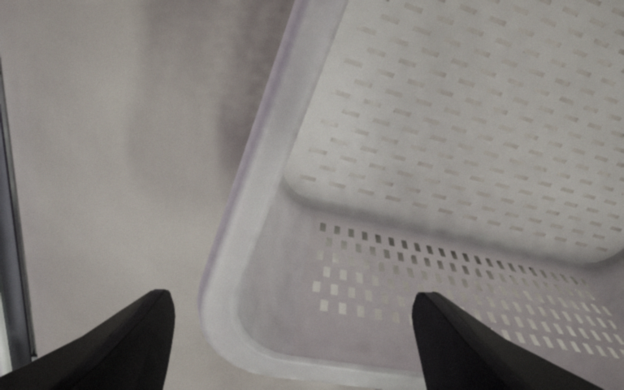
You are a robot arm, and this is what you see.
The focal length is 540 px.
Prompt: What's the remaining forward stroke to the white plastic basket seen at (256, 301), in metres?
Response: 0.057 metres

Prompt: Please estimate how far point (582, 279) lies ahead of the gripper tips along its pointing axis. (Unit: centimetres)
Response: 15.7 centimetres

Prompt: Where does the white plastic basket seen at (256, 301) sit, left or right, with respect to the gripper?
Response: left

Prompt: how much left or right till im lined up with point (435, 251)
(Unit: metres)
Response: right by 0.082 metres

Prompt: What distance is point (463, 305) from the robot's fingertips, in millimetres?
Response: 204 millimetres

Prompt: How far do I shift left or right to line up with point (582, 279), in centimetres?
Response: right by 20.8 centimetres

